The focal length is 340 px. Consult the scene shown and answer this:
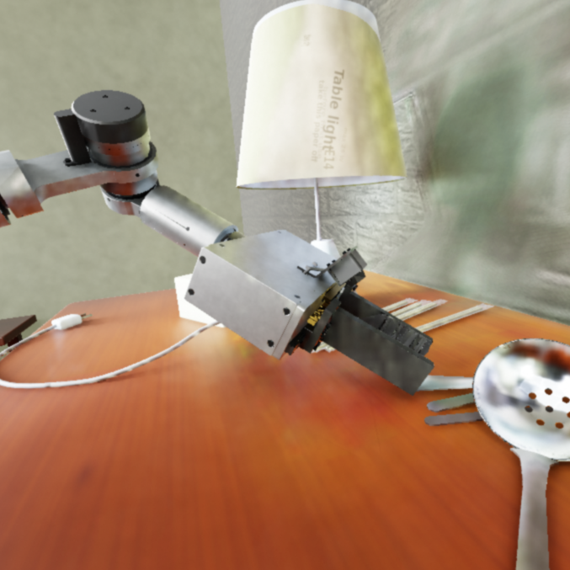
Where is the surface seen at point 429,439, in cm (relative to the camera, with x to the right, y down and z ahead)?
(9.0, 9.5, 20.4)

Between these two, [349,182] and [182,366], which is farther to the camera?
[349,182]

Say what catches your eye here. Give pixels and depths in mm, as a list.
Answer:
- wrapped chopsticks (447, 320): 385 mm
- small white lamp cable (70, 322): 499 mm
- silver perforated steel ladle (560, 365): 206 mm

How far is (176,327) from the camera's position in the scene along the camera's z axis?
18.20 inches

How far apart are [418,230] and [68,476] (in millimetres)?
573

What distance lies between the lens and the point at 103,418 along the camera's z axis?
10.37 inches

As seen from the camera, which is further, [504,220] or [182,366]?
[504,220]

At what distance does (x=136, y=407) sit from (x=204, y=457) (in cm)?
9.4

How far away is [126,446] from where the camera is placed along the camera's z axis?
0.228m

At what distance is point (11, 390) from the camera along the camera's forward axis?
32.3 cm

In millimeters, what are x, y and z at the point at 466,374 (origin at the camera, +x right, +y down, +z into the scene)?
(152, 74, 274)

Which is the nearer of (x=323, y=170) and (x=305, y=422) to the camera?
(x=305, y=422)

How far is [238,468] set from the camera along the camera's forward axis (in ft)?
0.650

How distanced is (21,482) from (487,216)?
0.543 metres

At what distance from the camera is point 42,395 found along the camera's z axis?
12.13 inches

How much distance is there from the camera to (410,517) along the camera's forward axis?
157mm

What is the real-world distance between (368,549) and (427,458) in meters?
0.066

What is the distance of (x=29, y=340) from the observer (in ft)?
1.509
